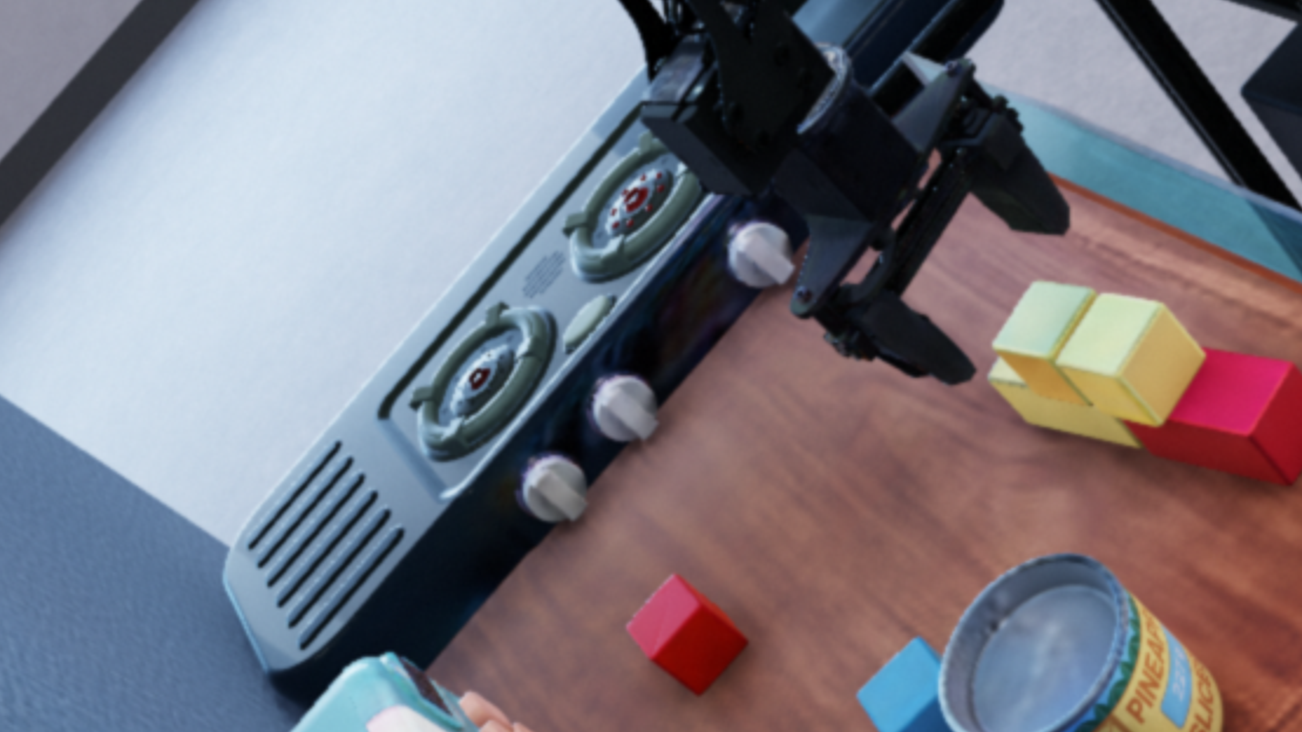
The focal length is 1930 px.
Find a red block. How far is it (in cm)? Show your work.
Position in the image: (690, 641)
Endpoints: (648, 600), (724, 670)
Apparent span = √((724 − 648)² + (670 − 600)²) = 103 px
True span ≈ 4.1 cm
Distance = focal length × true span / apparent span = 1930 × 4.1 / 103 = 76.8 cm
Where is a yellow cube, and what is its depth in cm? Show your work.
Position in the image: (1141, 350)
Endpoints: (1080, 323), (1184, 392)
Apparent span = √((1184 − 1080)² + (392 − 323)²) = 125 px
True span ≈ 4.0 cm
Distance = focal length × true span / apparent span = 1930 × 4.0 / 125 = 61.8 cm
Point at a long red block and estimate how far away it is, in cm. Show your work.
Position in the image: (1223, 404)
Endpoints: (1215, 468), (1241, 354)
Apparent span = √((1241 − 1215)² + (468 − 354)²) = 117 px
True span ≈ 3.9 cm
Distance = focal length × true span / apparent span = 1930 × 3.9 / 117 = 64.3 cm
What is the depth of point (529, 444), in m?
0.86
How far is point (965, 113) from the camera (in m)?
0.62
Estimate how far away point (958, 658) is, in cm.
58.3
